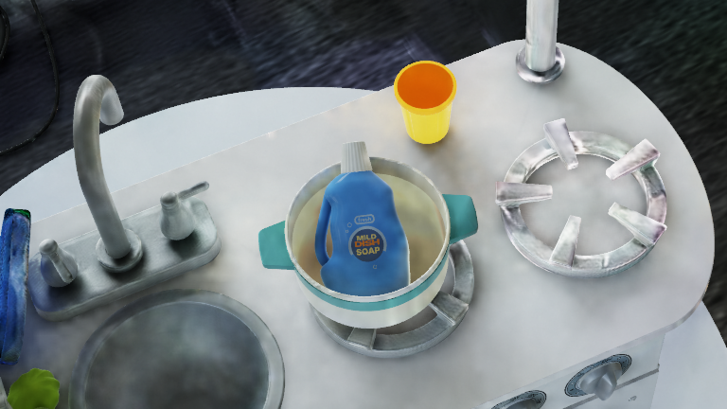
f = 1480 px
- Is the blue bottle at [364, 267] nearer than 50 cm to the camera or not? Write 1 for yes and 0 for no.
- 0
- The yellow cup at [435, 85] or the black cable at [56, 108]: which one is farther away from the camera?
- My answer is the black cable.
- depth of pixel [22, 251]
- The camera is 113.9 cm from pixel [22, 251].
